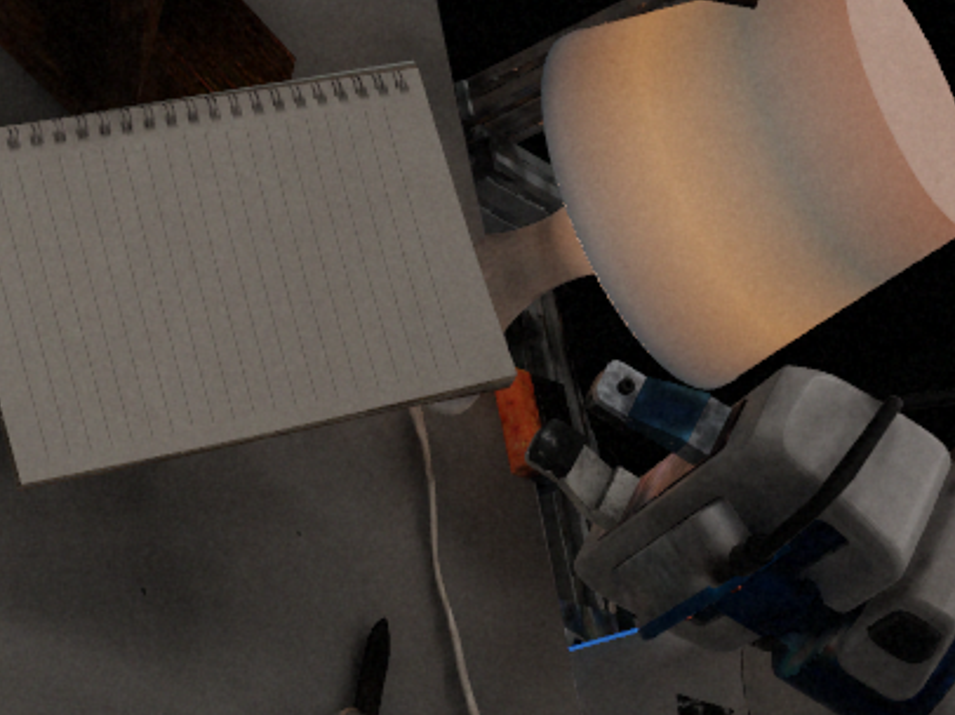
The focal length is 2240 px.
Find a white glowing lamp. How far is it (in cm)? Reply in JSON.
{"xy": [789, 170], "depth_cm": 100.6}
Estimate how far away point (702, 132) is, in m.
1.016
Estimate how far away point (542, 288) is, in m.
1.137
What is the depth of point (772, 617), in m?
0.835
